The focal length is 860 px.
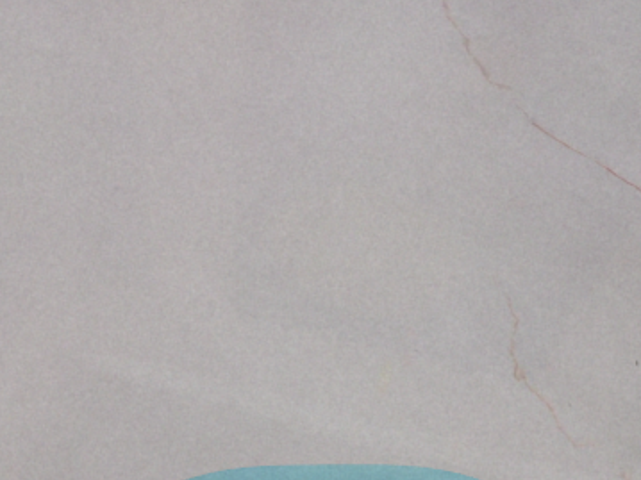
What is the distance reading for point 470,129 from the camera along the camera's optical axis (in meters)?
0.346

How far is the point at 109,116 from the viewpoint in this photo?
0.326 metres

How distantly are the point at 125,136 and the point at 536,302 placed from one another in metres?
0.160

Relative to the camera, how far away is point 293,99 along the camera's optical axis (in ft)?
1.131

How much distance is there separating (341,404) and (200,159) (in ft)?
0.363

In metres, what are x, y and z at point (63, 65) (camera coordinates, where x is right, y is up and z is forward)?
(-0.101, 0.068, 0.341)

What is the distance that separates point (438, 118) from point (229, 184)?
0.092m

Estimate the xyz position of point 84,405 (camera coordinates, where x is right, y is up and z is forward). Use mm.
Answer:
(-70, -49, 249)

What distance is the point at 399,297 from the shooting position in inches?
11.39

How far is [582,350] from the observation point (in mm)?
284

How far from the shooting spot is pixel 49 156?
1.018 feet

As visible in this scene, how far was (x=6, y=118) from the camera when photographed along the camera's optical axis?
319mm

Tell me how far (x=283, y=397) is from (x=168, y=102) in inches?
5.29

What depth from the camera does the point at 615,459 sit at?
26.0cm

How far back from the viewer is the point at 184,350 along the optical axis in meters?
0.266

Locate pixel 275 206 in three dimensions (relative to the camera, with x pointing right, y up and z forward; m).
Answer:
(-0.016, 0.012, 0.308)
